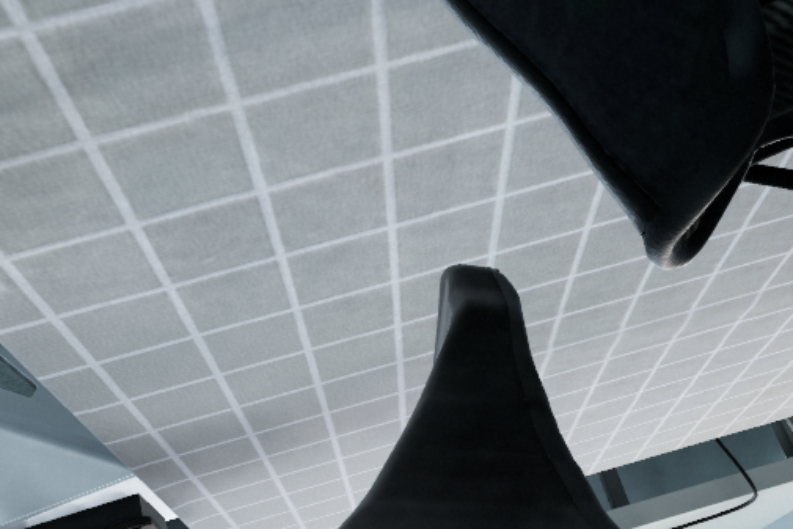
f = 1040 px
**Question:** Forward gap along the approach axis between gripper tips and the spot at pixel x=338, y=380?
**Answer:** 293 millimeters.

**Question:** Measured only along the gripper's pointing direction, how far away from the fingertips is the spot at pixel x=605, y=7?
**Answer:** 29 millimeters.

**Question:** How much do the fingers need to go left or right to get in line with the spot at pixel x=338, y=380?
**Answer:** 36 millimeters to the left.

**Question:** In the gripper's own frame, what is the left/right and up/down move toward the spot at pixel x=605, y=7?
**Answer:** 5 millimeters to the left, then 31 millimeters up.

